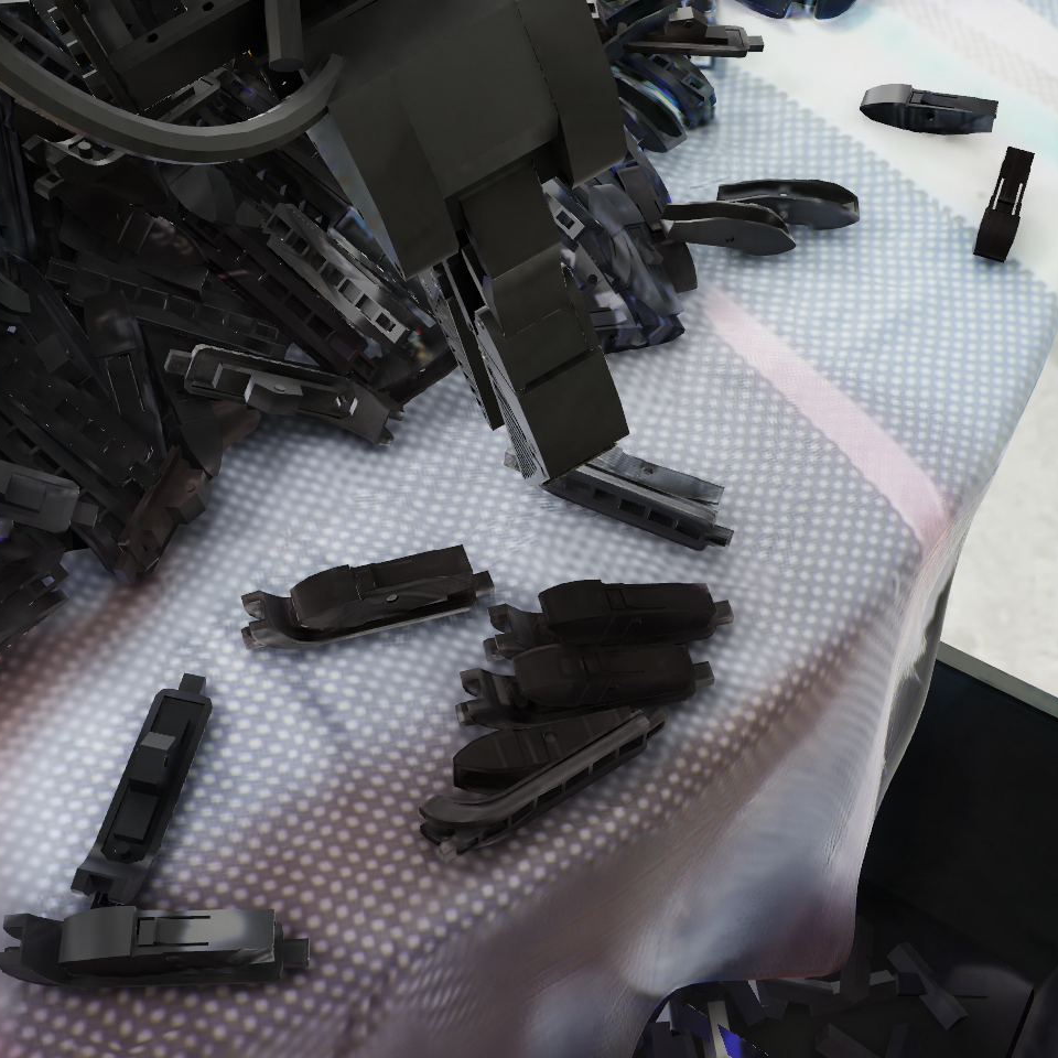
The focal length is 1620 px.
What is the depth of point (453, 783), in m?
0.457
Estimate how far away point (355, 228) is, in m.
0.536
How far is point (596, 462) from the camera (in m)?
0.517
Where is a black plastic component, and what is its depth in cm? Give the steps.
Location: (441, 571)
Opposite edges: (294, 609), (470, 565)
Span in the image = sqrt((470 - 294)^2 + (609 - 565)^2) = 181 px
True span ≈ 5.4 cm
Depth = focal length * true span / span in the image = 1620 * 5.4 / 181 = 48.3 cm
